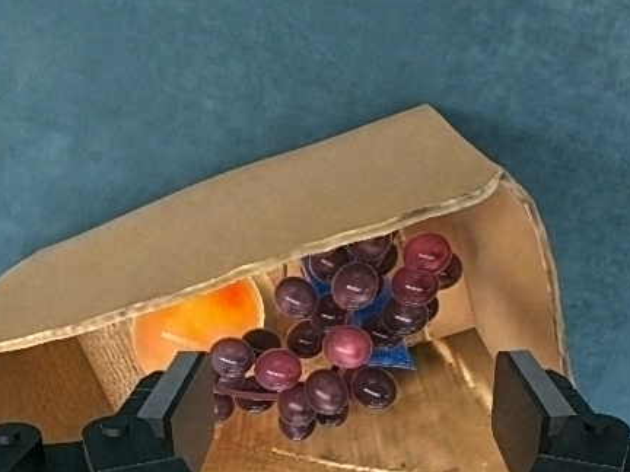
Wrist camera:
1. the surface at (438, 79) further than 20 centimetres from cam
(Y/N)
Y
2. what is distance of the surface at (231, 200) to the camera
I'd estimate 28.2 centimetres.
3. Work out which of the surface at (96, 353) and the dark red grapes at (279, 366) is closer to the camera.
That would be the dark red grapes at (279, 366).
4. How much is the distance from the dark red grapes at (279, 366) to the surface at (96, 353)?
approx 14.8 centimetres
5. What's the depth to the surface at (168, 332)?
Around 31.1 centimetres.
